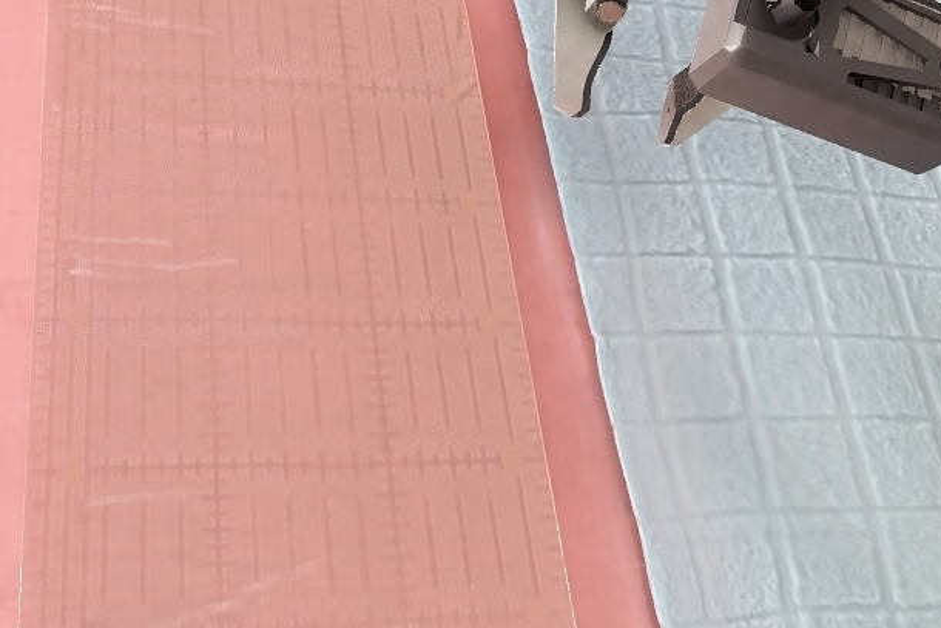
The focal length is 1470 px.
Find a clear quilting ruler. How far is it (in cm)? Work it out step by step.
Position in the image: (323, 164)
Edge pixels: (38, 189), (498, 189)
Size in pixels = 498 − 38 = 460 px
Real size ≈ 15.0 cm
Depth = focal length × real size ÷ size in pixels = 1470 × 15.0 ÷ 460 = 47.9 cm
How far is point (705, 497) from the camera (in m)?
0.467
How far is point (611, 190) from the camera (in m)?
0.534
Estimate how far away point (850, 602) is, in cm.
46.1
